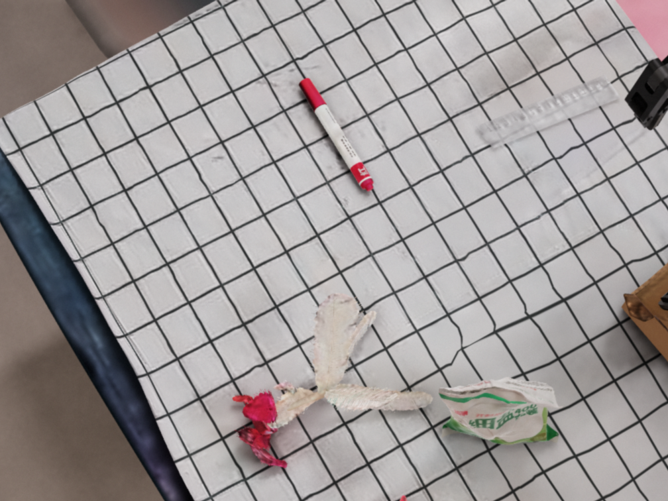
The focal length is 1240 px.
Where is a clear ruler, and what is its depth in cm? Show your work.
Pixel: (501, 128)
Opposite edges: (483, 137), (612, 86)
Apparent span = √((612 − 483)² + (137 − 86)²) = 139 px
Physical span ≈ 15.7 cm
Distance = focal length × physical span ÷ apparent span = 1240 × 15.7 ÷ 139 = 140.1 cm
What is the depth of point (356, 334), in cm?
126.3
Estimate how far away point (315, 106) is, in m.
1.34
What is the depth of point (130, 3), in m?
1.64
